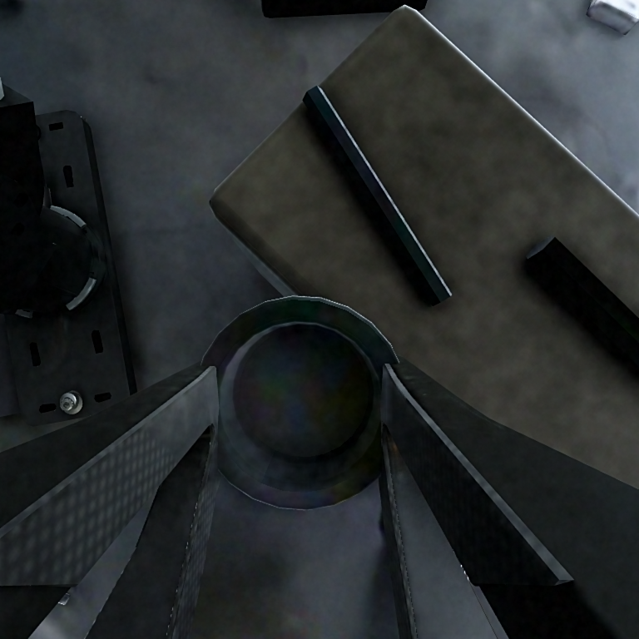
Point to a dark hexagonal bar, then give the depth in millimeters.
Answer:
(549,258), 129 millimeters

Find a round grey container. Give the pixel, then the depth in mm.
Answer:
(296,453), 85 mm

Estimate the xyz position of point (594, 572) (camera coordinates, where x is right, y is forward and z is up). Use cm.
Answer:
(1.7, 2.3, -1.5)

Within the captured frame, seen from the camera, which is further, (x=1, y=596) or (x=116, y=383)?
(x=116, y=383)

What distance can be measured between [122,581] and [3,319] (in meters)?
0.27

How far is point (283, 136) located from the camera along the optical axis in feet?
0.46

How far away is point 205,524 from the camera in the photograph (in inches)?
2.71

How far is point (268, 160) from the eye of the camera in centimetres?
14.0

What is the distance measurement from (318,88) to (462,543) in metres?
0.14

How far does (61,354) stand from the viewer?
24.8 cm

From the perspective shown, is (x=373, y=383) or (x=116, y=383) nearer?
(x=373, y=383)

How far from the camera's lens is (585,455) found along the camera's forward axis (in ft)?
0.45

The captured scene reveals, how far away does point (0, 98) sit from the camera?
0.461 ft

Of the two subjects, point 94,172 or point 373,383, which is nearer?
point 373,383

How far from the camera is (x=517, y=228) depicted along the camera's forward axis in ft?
0.46

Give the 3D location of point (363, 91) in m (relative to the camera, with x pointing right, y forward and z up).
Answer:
(0.016, 0.142, 0.083)

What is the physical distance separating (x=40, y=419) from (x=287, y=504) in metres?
0.24

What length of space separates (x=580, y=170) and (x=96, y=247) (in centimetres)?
25.5

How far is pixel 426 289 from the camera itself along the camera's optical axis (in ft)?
0.44

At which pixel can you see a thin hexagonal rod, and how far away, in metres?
(354, 163), 0.133 metres
